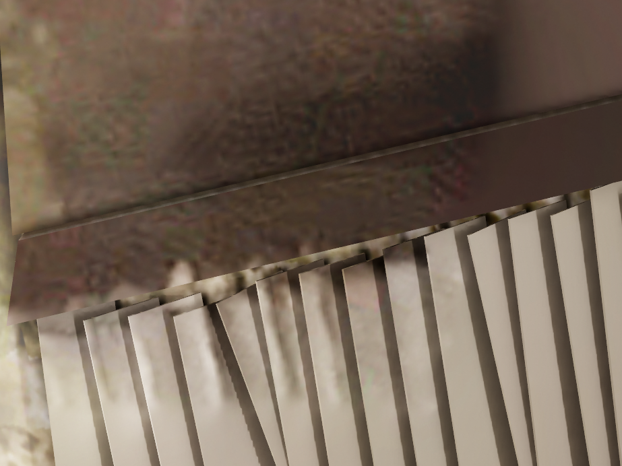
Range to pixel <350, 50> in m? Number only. 0.285
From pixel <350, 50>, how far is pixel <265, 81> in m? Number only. 0.025
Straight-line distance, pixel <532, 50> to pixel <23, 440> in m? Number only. 0.187
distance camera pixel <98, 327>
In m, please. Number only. 0.295
